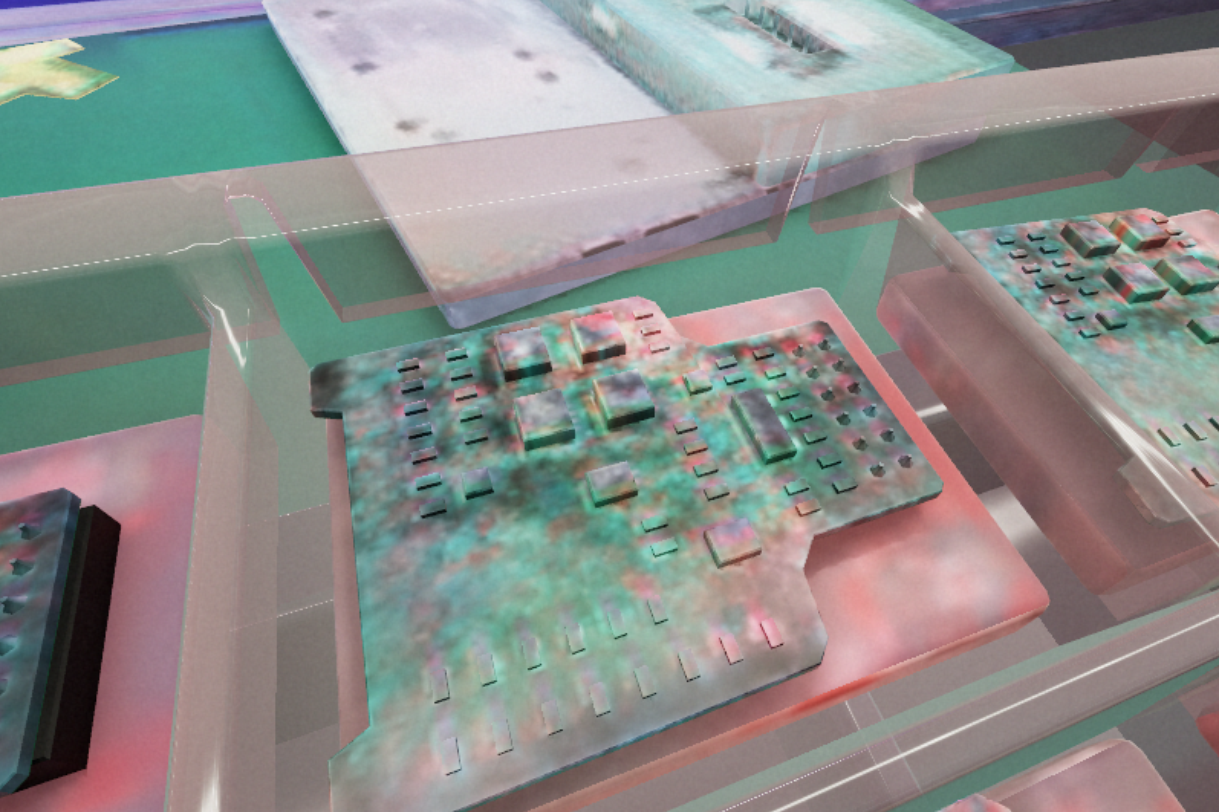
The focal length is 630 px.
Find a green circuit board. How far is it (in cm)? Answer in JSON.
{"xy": [513, 644], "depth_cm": 6.0}
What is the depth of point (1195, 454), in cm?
8.0
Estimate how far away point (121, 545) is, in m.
0.071
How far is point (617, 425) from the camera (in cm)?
7.7
